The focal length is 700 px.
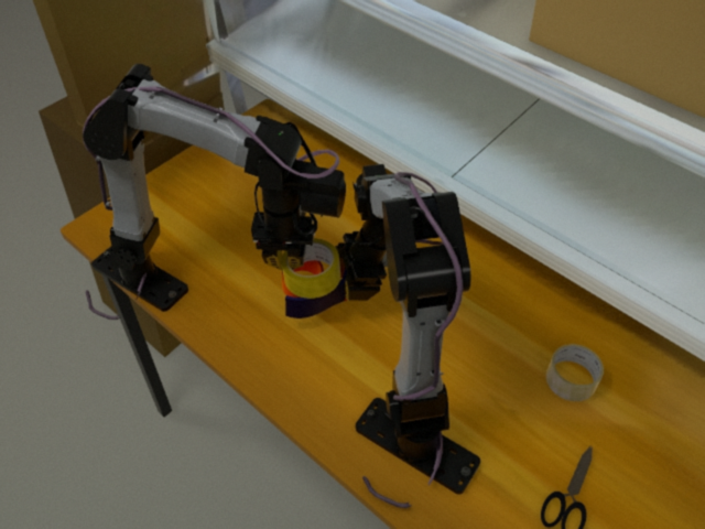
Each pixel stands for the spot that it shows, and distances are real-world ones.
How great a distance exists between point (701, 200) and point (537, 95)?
1.488 feet

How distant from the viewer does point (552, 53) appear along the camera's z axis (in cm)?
100.6

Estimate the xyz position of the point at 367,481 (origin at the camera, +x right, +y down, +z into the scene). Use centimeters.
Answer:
(2.3, 33.3, 108.2)

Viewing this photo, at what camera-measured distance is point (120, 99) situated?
97.1 cm

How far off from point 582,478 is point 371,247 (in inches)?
19.22

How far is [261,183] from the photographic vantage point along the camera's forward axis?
1032 millimetres

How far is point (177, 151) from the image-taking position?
1720 mm

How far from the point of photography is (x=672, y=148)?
0.90m

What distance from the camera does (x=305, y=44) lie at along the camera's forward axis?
5.290 feet

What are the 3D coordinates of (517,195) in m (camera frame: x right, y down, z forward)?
(0.304, -0.127, 1.296)

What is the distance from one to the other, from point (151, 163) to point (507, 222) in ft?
2.88

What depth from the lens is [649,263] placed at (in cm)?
118.4

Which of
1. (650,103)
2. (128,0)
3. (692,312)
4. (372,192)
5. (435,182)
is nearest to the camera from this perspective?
(650,103)

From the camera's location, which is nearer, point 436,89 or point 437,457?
point 437,457

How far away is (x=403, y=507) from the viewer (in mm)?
1050

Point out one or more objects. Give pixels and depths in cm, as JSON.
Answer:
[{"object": "yellow tape roll", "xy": [321, 252], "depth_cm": 123.9}, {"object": "scissors", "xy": [578, 483], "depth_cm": 108.2}, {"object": "clear tape roll", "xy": [585, 391], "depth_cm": 115.8}]

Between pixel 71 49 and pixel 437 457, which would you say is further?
pixel 71 49

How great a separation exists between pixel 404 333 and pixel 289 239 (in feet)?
0.93
